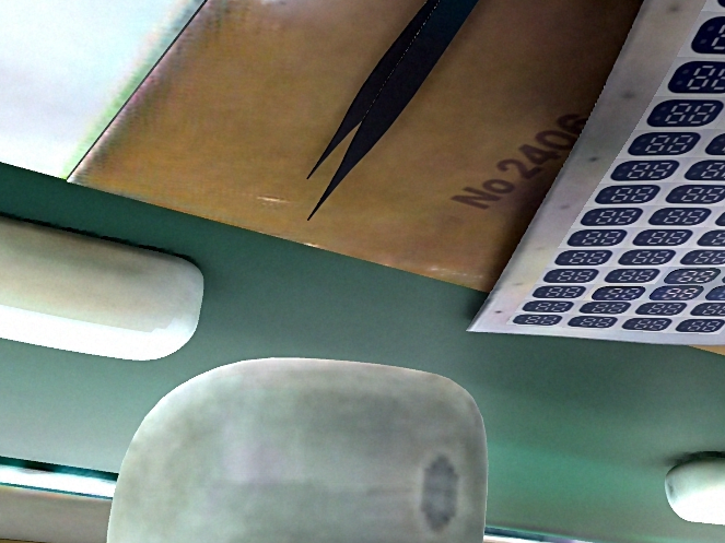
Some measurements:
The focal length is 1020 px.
Q1. Depth reading at pixel (x=218, y=385)?
A1. 10.2 centimeters

Q2. What's the depth to pixel (x=36, y=119)?
A2. 30.3 centimeters

Q3. Which object lies further away from the lens, the black tweezers at (x=430, y=30) or pixel (x=31, y=209)?
A3. Pixel (x=31, y=209)

Q4. What is the depth value of pixel (x=220, y=488)?
A4. 9.4 centimeters

